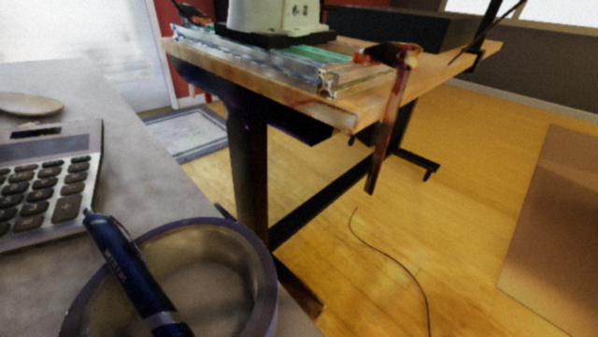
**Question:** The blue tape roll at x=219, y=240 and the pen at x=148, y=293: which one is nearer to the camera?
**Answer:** The pen

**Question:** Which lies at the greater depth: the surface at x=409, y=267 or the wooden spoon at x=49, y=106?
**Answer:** The surface at x=409, y=267

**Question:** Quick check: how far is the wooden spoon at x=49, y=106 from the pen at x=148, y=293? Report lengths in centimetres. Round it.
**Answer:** 35 cm

